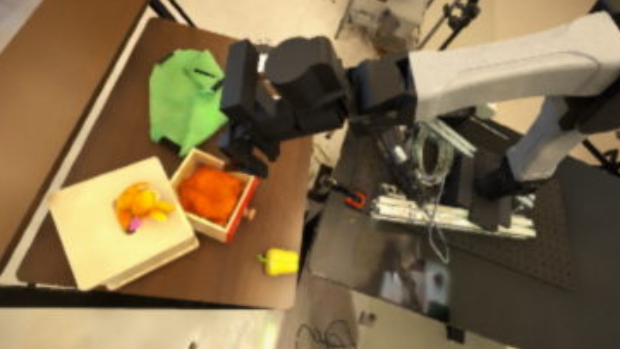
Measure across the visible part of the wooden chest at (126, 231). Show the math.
True size ≈ 18.2 cm
Edges: (105, 173), (142, 274)
Size in the image = √((142 − 105)² + (274 − 173)²) = 108 px
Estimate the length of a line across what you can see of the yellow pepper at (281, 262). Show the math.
True size ≈ 6.3 cm
Edges: (263, 262), (297, 262)
Size in the image = 297 − 263 = 34 px
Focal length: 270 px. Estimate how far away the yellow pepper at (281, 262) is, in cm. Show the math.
Depth = focal length × true size ÷ size in the image = 270 × 6.3 ÷ 34 = 50.0 cm
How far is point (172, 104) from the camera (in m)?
0.611
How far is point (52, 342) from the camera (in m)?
0.930
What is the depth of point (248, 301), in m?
0.498
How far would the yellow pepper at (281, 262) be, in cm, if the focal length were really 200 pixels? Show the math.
Depth = focal length × true size ÷ size in the image = 200 × 6.3 ÷ 34 = 37.1 cm
